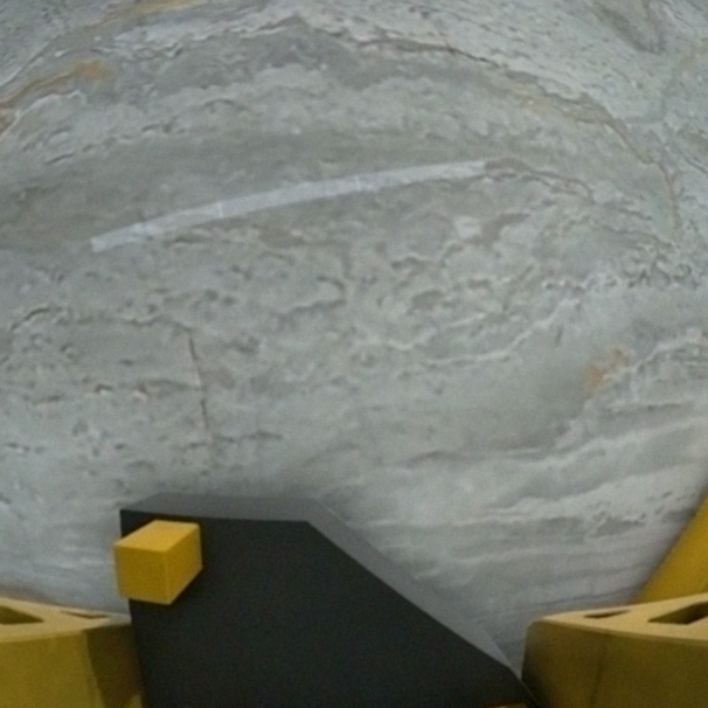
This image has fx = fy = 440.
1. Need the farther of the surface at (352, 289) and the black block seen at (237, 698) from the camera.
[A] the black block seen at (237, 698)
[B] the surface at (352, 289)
B
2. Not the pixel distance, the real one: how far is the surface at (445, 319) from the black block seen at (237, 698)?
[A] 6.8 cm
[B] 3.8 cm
A
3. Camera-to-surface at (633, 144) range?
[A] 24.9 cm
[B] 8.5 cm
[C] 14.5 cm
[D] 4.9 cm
B
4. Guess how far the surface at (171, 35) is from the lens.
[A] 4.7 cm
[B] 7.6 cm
B
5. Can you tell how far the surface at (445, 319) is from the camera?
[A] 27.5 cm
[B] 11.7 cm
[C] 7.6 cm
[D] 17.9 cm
C
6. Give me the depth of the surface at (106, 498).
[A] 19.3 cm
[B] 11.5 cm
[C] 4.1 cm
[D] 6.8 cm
D
